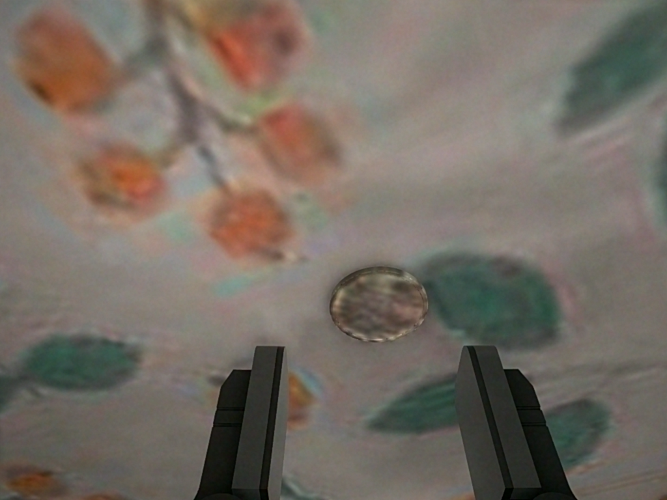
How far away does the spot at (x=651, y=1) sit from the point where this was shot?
Maybe 10.2 centimetres.

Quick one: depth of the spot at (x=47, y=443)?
Roughly 18.6 centimetres from the viewpoint.

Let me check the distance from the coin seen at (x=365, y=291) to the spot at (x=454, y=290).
I'd say 2.3 centimetres.

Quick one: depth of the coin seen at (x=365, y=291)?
Its depth is about 14.2 centimetres.

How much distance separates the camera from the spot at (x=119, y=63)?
I'd estimate 11.0 centimetres.

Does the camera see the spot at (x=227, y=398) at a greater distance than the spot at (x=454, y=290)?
nope

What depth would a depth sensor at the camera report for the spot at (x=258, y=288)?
Depth: 14.5 centimetres.

